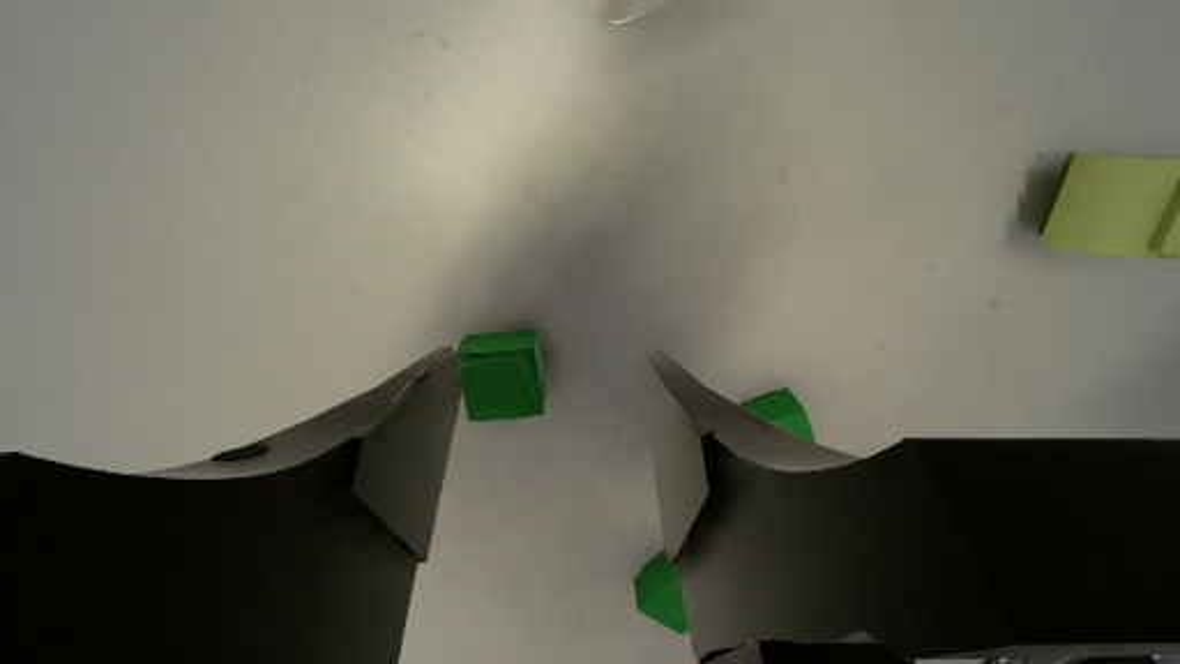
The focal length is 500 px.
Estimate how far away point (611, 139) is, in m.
0.183
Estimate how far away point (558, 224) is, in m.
0.195
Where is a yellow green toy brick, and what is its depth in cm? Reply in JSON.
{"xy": [1121, 222], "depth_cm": 16.5}
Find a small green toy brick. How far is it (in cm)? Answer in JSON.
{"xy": [494, 356], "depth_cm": 19.6}
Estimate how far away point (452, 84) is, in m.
0.174
